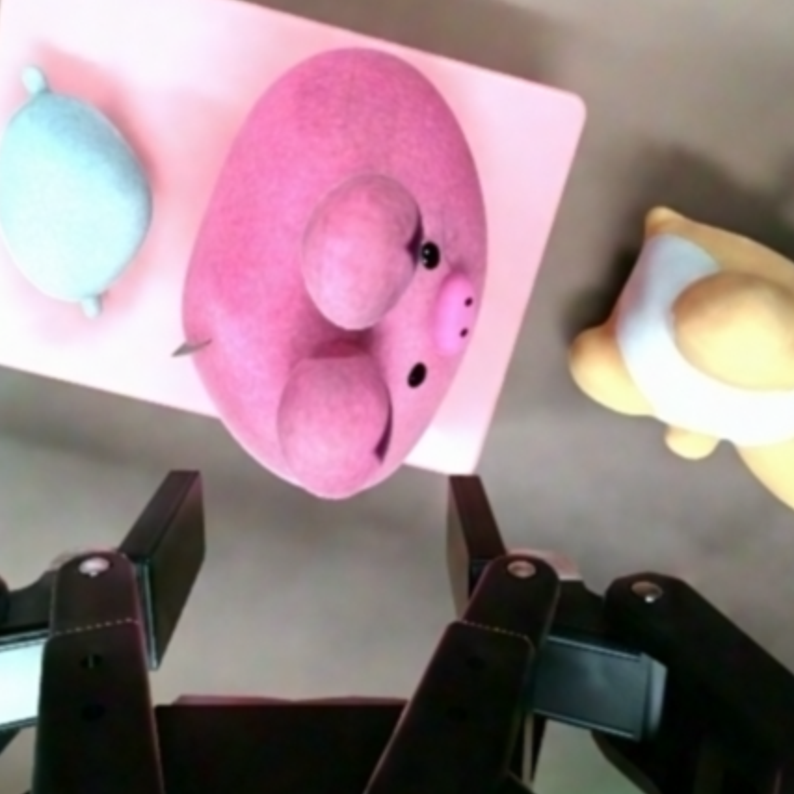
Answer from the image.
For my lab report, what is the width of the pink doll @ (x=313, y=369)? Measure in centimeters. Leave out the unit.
11.6
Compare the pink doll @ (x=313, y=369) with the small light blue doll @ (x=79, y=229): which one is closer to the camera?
pink doll
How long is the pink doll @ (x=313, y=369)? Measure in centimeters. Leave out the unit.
17.1
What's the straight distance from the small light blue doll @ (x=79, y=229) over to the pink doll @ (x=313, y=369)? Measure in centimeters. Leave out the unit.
16.9
